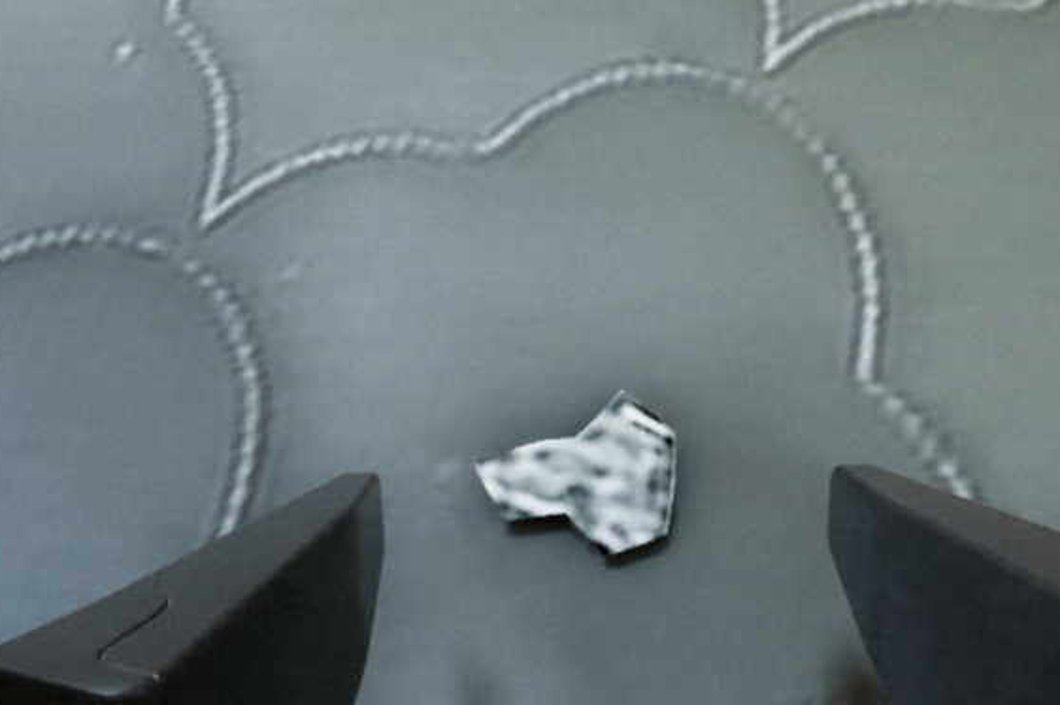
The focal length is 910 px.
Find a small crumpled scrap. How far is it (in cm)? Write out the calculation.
Position in the image: (610, 494)
Edge pixels: (533, 516), (675, 447)
Apparent size = sqrt((675 - 533)**2 + (516 - 447)**2) = 158 px
True size ~ 2.6 cm
Depth = focal length * true size / apparent size = 910 * 2.6 / 158 = 15.0 cm
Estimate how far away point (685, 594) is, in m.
0.14
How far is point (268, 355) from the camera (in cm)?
16.2
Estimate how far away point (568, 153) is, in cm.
17.3
